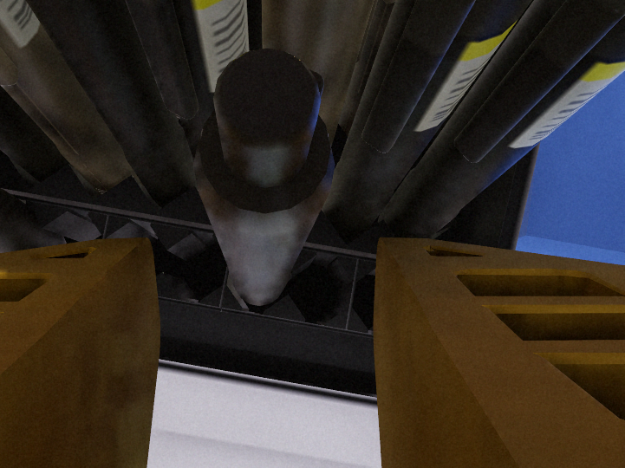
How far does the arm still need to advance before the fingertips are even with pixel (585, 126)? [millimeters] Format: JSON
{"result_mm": 68}

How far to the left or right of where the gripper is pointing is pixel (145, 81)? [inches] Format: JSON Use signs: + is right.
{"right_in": -0.6}

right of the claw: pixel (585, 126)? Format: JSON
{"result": true}

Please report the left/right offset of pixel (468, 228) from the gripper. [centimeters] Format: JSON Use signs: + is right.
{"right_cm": 3.7}

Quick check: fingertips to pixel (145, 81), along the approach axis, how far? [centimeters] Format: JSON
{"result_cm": 2.2}

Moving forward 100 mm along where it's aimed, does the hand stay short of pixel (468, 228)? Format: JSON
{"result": false}

